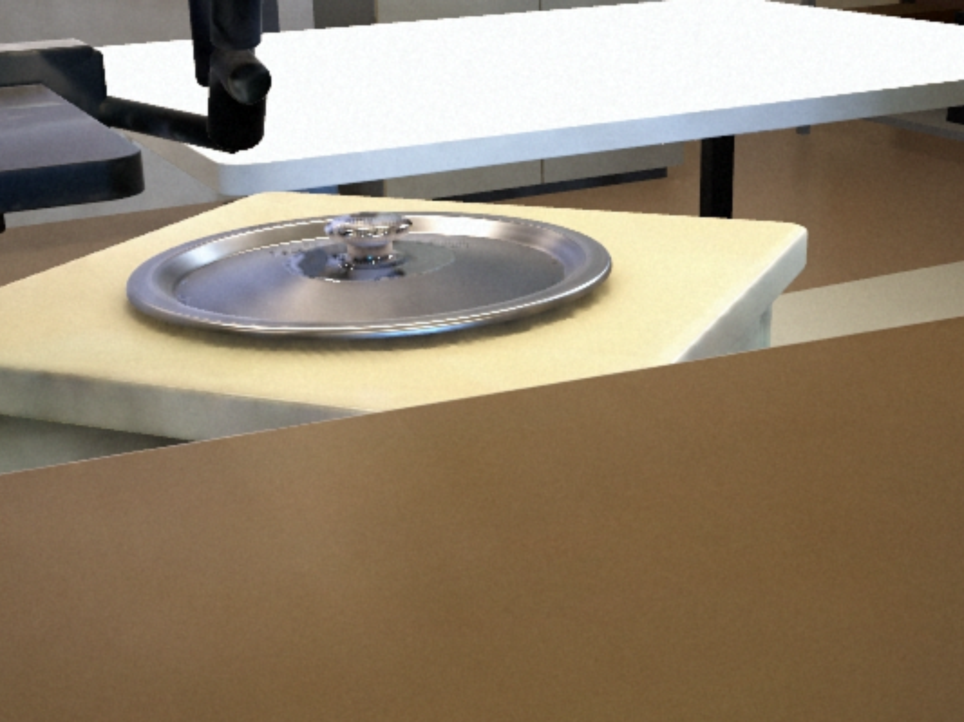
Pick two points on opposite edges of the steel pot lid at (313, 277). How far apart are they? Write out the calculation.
Physical size ≈ 9.6 cm
Endpoints: (126, 287), (612, 262)
Size in the image = √((612 - 126)² + (287 - 262)²) = 487 px
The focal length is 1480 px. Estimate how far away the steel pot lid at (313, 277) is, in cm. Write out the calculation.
Distance from the camera = focal length × physical size / size in the image = 1480 × 9.6 / 487 = 29.2 cm
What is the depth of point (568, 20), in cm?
157.0
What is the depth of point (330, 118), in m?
1.037
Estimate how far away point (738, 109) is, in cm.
104.1
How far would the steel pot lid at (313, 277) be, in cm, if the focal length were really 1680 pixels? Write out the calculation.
Distance from the camera = focal length × physical size / size in the image = 1680 × 9.6 / 487 = 33.1 cm
